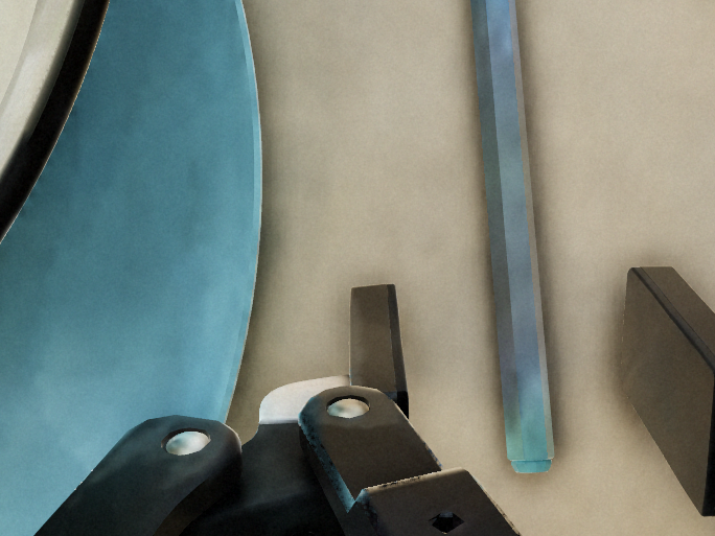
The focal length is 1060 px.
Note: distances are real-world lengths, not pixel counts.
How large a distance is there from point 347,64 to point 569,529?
8.8 centimetres

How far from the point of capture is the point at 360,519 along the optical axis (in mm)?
99

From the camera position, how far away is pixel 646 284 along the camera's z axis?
0.16m

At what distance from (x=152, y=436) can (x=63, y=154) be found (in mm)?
73

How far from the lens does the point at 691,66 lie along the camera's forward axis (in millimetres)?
187

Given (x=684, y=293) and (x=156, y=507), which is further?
(x=684, y=293)

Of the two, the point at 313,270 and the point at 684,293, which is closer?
the point at 684,293

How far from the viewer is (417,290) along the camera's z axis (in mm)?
181

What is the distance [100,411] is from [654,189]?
100 millimetres

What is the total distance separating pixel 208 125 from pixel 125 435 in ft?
0.21

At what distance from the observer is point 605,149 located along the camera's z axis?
0.606 feet

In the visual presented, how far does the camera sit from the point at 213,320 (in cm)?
16.1

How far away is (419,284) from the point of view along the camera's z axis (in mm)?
182

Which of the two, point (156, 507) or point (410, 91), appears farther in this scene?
point (410, 91)

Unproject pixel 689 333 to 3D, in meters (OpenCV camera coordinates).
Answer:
(0.044, 0.009, 0.142)

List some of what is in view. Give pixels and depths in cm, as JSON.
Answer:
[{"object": "blue stick", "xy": [492, 35], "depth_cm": 18.0}]

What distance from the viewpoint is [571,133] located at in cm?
18.5

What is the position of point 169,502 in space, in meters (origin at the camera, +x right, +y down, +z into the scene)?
(-0.019, 0.024, 0.106)
